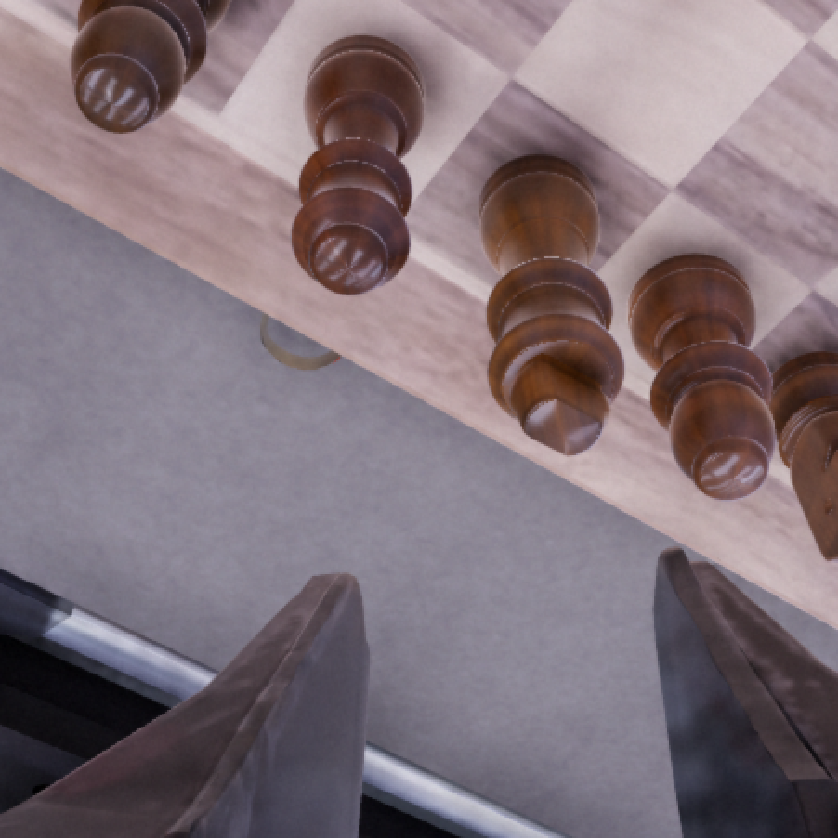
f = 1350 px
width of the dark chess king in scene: 17 mm
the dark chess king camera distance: 193 mm
